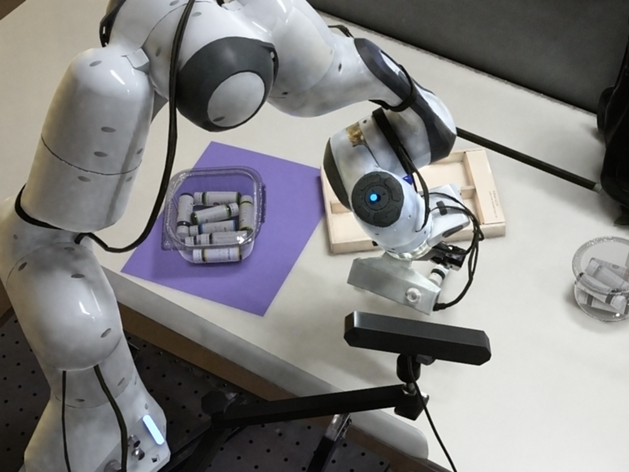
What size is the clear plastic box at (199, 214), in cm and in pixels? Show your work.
Real span ≈ 16.7 cm
Edges: (163, 214), (265, 214)
Span in the image = 265 - 163 = 102 px
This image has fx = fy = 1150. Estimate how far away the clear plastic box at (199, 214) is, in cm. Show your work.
Depth = focal length * real span / span in the image = 1150 * 16.7 / 102 = 188.3 cm
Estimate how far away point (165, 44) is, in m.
1.173
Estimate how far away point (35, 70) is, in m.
2.211
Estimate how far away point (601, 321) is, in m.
1.772
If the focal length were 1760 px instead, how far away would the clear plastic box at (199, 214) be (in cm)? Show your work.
Depth = focal length * real span / span in the image = 1760 * 16.7 / 102 = 288.2 cm
